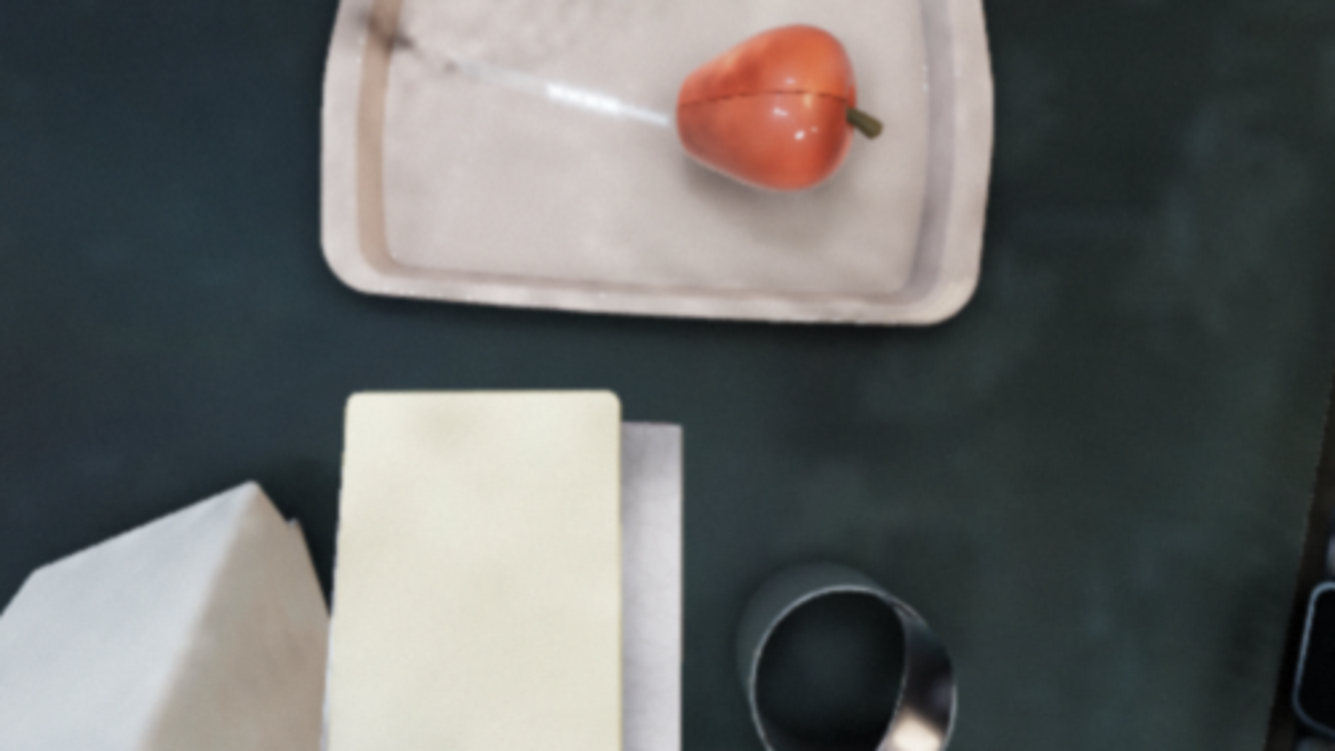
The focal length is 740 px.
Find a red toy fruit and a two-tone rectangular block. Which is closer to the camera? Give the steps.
Red toy fruit: pixel (767, 97), depth ≈ 20.8 cm
Two-tone rectangular block: pixel (500, 696), depth ≈ 6.2 cm
Depths: 6.2 < 20.8
Closer: two-tone rectangular block
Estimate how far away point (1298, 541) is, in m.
0.235
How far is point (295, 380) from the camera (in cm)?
25.1
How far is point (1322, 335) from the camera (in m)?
0.245
